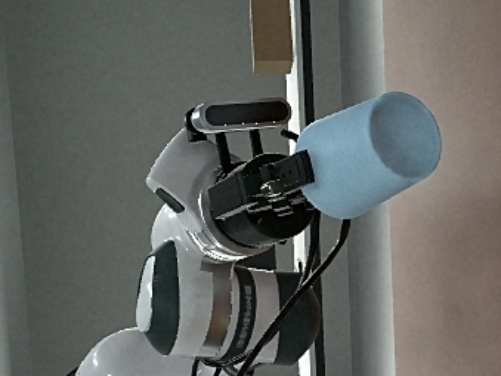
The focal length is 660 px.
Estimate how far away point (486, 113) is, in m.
0.803
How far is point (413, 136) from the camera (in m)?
0.420
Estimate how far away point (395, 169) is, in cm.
40.6
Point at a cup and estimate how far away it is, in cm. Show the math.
Pixel: (353, 175)
Endpoints: (314, 177), (438, 128)
Size in pixels = √((438 − 314)² + (177 − 128)²) = 133 px
True size ≈ 8.7 cm
Depth = focal length × true size ÷ size in pixels = 660 × 8.7 ÷ 133 = 43.2 cm
